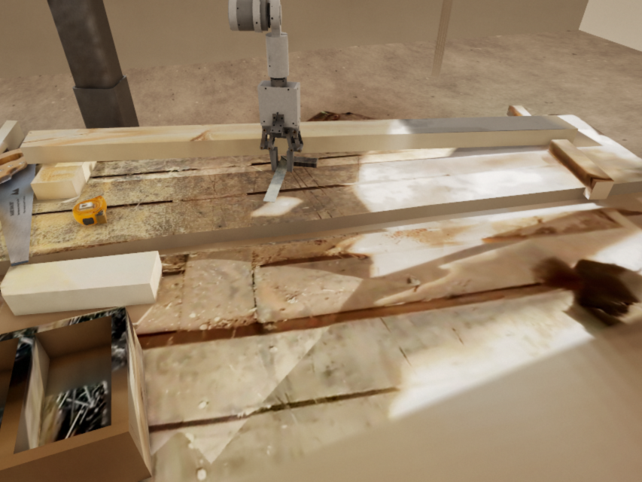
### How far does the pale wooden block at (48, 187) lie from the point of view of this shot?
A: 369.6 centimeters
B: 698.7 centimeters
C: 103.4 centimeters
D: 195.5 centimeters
C: 103.4 centimeters

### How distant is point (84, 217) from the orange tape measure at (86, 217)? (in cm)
0.5 centimeters

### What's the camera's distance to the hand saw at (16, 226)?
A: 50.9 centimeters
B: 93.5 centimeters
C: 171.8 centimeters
B: 93.5 centimeters

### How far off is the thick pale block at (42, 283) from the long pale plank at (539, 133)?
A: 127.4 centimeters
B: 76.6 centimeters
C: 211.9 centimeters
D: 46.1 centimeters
A: 127.4 centimeters

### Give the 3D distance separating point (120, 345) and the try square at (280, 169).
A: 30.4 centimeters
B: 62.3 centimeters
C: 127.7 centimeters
B: 62.3 centimeters

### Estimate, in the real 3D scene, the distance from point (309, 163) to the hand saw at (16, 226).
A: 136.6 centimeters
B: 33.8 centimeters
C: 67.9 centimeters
C: 67.9 centimeters

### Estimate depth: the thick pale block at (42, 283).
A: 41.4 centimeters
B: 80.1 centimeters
B: 80.1 centimeters

